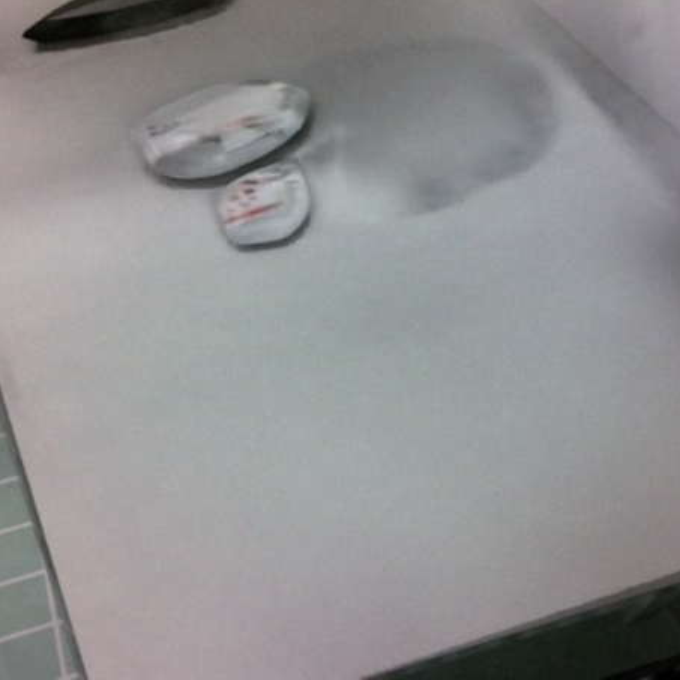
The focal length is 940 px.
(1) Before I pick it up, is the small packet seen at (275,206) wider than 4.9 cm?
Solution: Yes.
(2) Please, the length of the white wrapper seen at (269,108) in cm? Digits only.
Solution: 17.3
